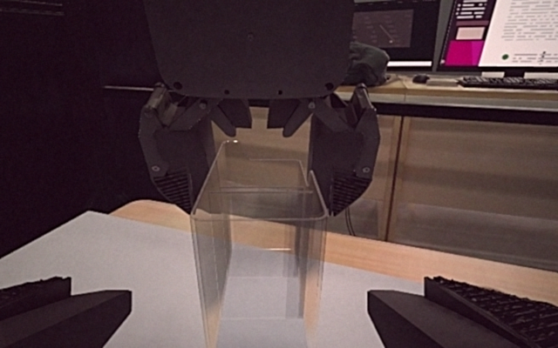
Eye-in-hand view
**How far into the scene is the spot at pixel 176,70, counting from the camera, in cm? No need to be exact. Leave out the unit.**
14

**What's the range from the camera to the spot at pixel 43,164, in cm? No need to be exact. Leave out the unit.**
153

**Need depth of the spot at pixel 331,29 from the camera. I need it in cm. No need to be exact. Leave out the unit.**
13

